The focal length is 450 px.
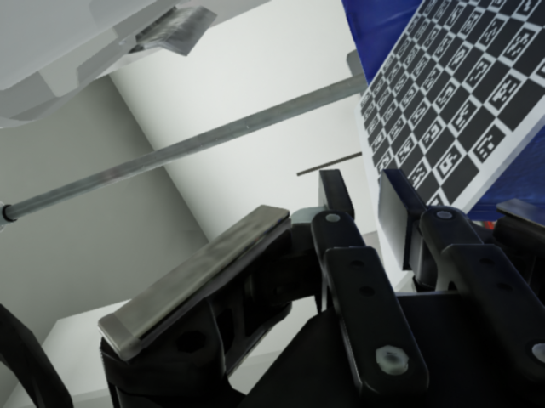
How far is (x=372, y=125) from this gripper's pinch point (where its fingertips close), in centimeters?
22.7

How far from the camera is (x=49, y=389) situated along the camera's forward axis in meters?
0.08

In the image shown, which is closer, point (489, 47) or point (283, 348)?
point (489, 47)

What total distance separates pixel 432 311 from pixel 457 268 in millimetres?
12

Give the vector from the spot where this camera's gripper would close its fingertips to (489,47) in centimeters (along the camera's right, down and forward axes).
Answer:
(8.4, -8.0, 7.1)

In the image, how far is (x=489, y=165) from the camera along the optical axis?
7.46 inches

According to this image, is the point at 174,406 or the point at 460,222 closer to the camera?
the point at 174,406

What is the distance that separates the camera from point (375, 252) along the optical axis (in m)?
0.10

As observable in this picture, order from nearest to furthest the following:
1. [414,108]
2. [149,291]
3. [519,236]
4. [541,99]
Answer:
[149,291] < [519,236] < [541,99] < [414,108]

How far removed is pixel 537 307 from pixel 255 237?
60 mm

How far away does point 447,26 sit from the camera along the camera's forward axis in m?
0.32

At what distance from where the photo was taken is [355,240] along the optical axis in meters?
0.12

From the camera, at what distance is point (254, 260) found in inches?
4.36

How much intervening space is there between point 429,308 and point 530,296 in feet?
0.06

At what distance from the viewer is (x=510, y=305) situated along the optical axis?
0.08 metres

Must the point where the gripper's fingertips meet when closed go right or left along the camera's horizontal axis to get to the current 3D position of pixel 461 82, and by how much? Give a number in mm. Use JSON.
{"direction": "right", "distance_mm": 74}

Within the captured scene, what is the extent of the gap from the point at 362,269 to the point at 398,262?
0.184ft

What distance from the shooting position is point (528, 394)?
71 millimetres

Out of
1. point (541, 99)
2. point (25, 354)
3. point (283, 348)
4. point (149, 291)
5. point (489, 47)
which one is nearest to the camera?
point (25, 354)

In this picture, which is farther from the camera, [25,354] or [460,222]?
[460,222]

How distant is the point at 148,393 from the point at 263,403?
0.92 inches

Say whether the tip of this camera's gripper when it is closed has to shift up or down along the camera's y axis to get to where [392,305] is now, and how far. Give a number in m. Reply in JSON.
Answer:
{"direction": "down", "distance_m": 0.023}

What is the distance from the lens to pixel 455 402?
0.07 meters

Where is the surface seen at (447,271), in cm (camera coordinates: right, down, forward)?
(4.0, 1.6, 10.4)

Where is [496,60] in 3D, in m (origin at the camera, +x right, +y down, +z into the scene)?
(0.113, -0.073, 0.228)

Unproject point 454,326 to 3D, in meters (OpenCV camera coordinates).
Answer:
(0.036, 0.024, 0.090)

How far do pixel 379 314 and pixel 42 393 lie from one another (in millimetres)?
60
